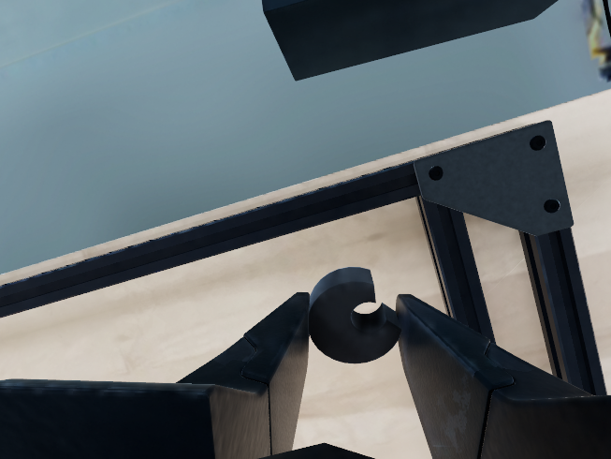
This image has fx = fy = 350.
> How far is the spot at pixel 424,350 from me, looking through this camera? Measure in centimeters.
about 8.3 cm
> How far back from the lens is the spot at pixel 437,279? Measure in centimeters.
about 22.5 cm
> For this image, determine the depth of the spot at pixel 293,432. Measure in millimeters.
about 83 mm
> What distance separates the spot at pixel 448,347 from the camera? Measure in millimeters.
about 72 mm
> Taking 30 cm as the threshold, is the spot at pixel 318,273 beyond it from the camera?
no
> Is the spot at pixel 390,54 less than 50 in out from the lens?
yes
